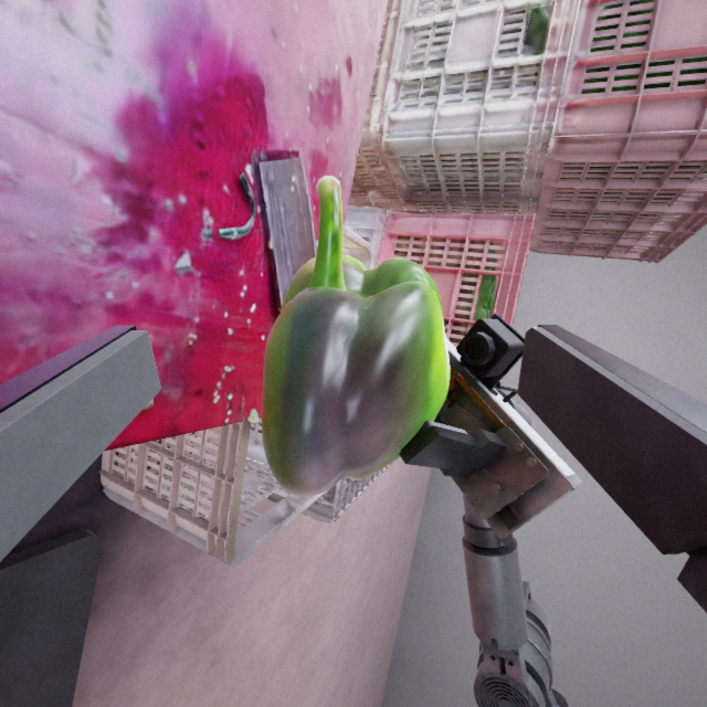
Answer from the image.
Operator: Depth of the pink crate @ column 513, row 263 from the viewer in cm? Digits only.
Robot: 67.1
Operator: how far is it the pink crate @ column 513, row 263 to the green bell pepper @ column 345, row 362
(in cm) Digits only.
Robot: 67.5
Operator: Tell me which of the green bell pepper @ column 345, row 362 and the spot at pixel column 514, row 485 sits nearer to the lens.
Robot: green bell pepper @ column 345, row 362
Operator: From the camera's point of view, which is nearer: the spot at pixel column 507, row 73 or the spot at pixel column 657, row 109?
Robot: spot at pixel column 657, row 109
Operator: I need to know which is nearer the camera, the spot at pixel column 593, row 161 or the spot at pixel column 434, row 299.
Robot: spot at pixel column 434, row 299
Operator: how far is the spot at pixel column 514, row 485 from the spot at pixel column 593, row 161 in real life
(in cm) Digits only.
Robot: 61.5
